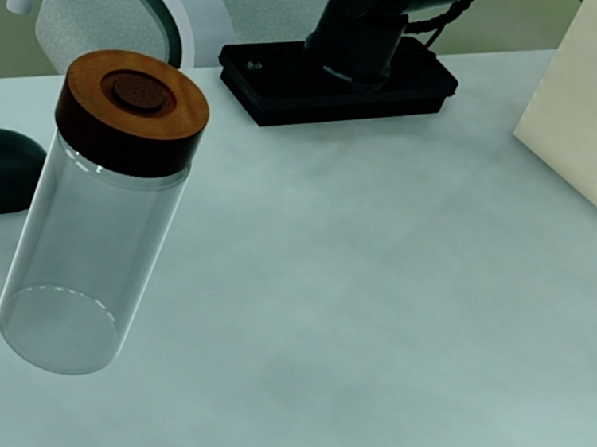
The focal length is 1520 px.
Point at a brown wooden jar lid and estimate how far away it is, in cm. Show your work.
Location: (100, 105)
Endpoints: (60, 90), (201, 137)
Apparent size = sqrt((201 - 60)**2 + (137 - 90)**2) = 149 px
Physical size ~ 7.7 cm
Depth = focal length * physical size / apparent size = 1520 * 7.7 / 149 = 78.6 cm
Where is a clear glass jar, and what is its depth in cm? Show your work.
Location: (79, 225)
Endpoints: (21, 234), (149, 276)
Apparent size = sqrt((149 - 21)**2 + (276 - 234)**2) = 135 px
Physical size ~ 7.5 cm
Depth = focal length * physical size / apparent size = 1520 * 7.5 / 135 = 84.4 cm
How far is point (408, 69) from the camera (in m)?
1.218
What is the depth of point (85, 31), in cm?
175.3
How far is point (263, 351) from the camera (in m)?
0.935
